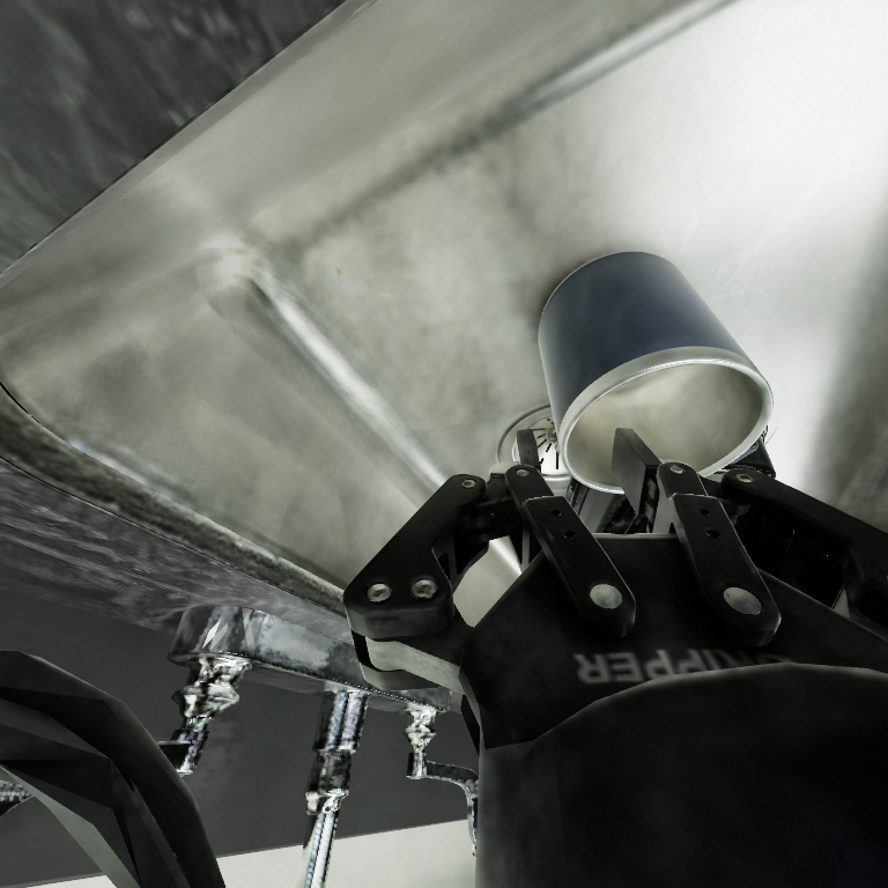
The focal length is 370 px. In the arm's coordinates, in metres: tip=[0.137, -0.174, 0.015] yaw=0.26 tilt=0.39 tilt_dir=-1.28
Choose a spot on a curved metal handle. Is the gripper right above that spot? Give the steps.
Curved metal handle: pixel (438, 771)
Going straight down, the gripper lands at: (551, 356)
Error right in the picture ≈ -0.093 m
Error up in the picture ≈ -0.299 m
Picture right, in the arm's axes = (cos(yaw), sin(yaw)) = (cos(0.26), sin(0.26)) = (0.966, 0.257)
Picture up, in the arm's axes = (-sin(yaw), cos(yaw)) = (-0.257, 0.966)
Move = error right × picture right + error up × picture up = -0.093 × (0.966, 0.257) + (-0.299) × (-0.257, 0.966) = (-0.013, -0.313) m
New position = tip + move = (0.137, -0.174) + (-0.013, -0.313) = (0.124, -0.487) m
Length of the move = √((-0.013)² + (-0.313)²) = 0.313 m
Lined up (within 0.02 m)? 0.313 ≥ 0.02, so no
